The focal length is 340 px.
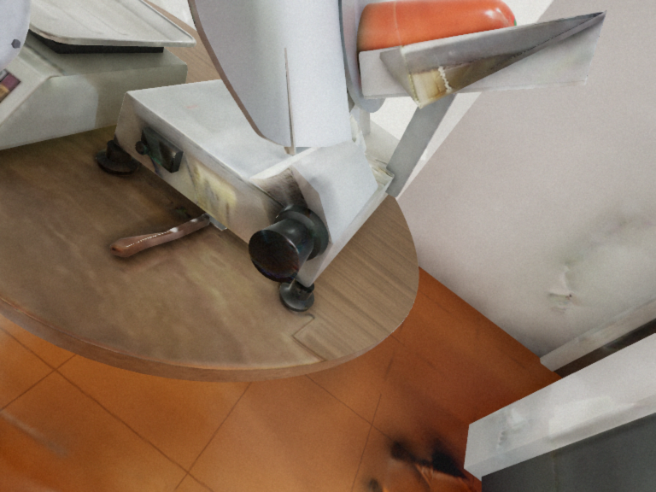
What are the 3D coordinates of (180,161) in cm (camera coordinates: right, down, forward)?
(-17.8, -10.2, 40.8)

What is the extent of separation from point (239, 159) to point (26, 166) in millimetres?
241

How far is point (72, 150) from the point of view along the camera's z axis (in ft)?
1.432

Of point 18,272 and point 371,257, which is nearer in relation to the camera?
point 18,272

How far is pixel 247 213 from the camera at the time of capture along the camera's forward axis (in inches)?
16.03

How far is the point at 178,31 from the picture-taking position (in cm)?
53.5

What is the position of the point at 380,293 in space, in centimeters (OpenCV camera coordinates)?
(8.3, 7.5, 53.5)

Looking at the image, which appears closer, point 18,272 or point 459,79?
point 18,272

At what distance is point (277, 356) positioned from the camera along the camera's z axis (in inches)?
14.78

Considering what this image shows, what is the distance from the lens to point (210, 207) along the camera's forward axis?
0.426 metres

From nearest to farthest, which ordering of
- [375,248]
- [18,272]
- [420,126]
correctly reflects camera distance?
[18,272] → [420,126] → [375,248]

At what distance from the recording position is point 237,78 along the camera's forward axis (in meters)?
0.260

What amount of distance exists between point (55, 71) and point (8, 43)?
0.260 m

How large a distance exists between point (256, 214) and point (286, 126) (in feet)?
0.374

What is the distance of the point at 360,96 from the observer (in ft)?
1.613

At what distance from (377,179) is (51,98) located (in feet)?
1.420

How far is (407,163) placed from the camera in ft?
1.918

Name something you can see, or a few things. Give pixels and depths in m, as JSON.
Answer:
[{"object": "meat slicer", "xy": [307, 189], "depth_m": 0.355}, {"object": "knife", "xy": [124, 244], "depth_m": 0.362}]
